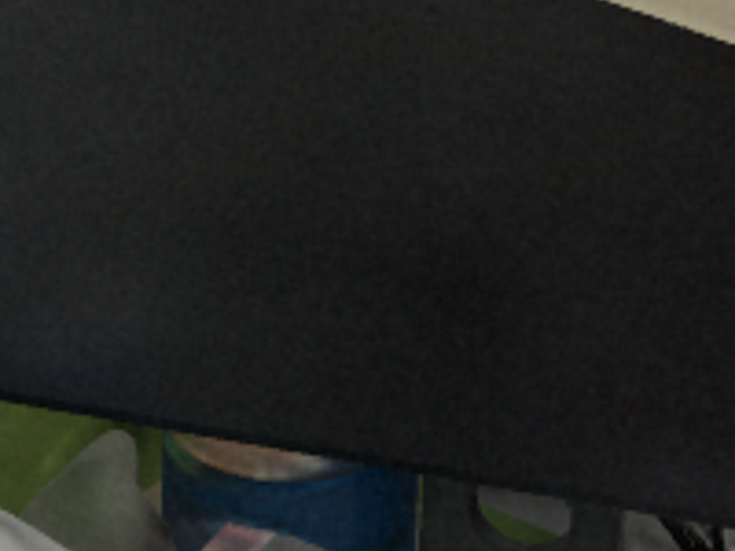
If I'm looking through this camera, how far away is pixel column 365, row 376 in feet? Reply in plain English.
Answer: In this image, the depth of pixel column 365, row 376 is roughly 6.2 ft.
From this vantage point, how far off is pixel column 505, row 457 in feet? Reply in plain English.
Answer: The depth of pixel column 505, row 457 is 6.2 ft.
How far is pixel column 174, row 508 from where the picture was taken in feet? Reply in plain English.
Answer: In camera coordinates, pixel column 174, row 508 has a depth of 6.7 ft.
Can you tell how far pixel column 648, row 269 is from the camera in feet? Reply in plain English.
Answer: The range from the camera to pixel column 648, row 269 is 6.0 ft.
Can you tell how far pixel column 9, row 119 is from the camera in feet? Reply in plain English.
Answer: The range from the camera to pixel column 9, row 119 is 6.1 ft.
